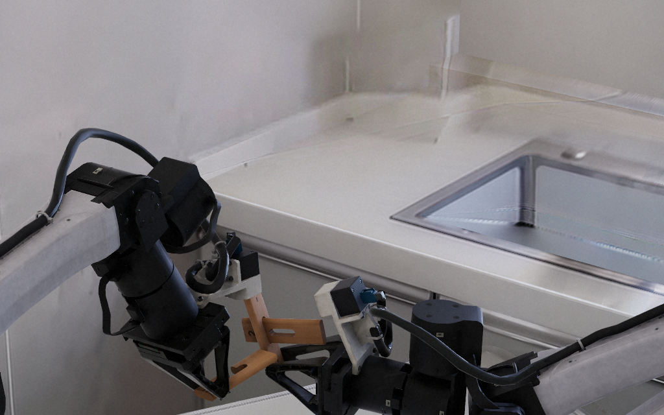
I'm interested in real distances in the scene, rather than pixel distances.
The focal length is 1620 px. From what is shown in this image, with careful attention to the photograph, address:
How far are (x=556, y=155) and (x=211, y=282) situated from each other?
1.17 metres

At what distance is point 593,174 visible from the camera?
102.21 inches

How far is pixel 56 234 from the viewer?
138.2 cm

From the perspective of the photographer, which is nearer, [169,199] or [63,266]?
[63,266]

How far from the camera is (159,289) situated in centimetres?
151.7

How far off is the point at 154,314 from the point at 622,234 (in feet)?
4.10

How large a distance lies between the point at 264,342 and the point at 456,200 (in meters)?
0.85

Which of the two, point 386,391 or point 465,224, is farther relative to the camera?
point 465,224

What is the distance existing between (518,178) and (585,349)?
1.05m

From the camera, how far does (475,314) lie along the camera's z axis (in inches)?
63.45

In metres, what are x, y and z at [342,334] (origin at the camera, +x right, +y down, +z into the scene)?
(0.010, 0.129, 1.642)

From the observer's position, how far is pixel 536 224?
8.850 feet

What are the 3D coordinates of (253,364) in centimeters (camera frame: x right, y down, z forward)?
(-8.0, 16.0, 164.8)

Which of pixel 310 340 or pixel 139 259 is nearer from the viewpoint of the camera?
pixel 139 259

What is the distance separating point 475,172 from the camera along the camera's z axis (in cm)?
257.5

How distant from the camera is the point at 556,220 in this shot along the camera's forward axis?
2.67m

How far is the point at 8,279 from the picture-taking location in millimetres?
1334
